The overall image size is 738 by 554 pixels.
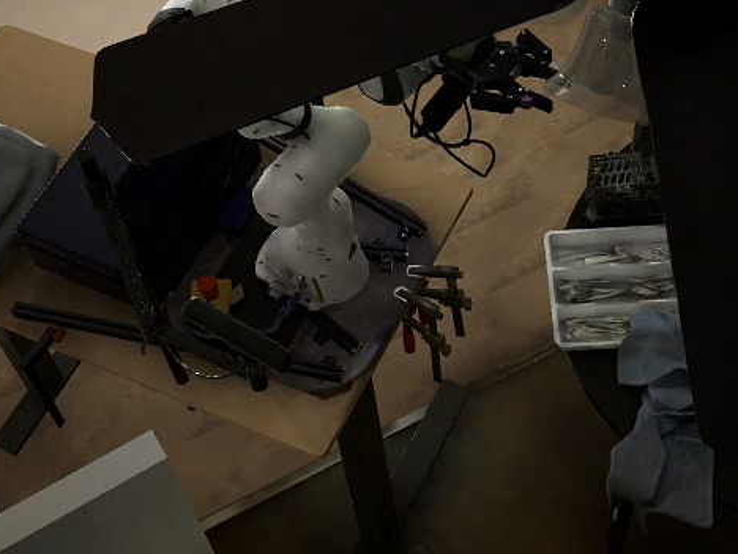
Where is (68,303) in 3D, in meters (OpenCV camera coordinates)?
(-0.602, 0.054, 2.703)

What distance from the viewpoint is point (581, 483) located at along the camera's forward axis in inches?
133.97

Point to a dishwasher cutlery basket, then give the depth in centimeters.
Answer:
[634,177], 284.3 centimeters

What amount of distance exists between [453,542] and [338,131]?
140.8cm

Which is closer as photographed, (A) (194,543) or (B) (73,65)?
(A) (194,543)

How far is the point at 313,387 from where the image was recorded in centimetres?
253.7

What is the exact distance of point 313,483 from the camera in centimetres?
347.0

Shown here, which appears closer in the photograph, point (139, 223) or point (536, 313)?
point (139, 223)

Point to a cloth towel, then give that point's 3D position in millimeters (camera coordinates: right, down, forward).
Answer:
[655,355], at (569, 157, 2672)

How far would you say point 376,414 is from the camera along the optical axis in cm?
286.1

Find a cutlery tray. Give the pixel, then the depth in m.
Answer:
[652, 239], 2.904 m

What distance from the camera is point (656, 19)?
1.36 metres

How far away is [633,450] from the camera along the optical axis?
2.61m

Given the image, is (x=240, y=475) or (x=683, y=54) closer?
(x=683, y=54)

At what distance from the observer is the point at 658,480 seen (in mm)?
2605

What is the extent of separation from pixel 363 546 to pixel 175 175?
1.20 m

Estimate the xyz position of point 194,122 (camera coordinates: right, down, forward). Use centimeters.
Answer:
(-17.9, -15.9, 138.6)

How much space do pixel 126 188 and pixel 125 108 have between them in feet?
3.39

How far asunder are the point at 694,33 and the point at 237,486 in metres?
2.36

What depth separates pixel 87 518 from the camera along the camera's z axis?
1269 mm
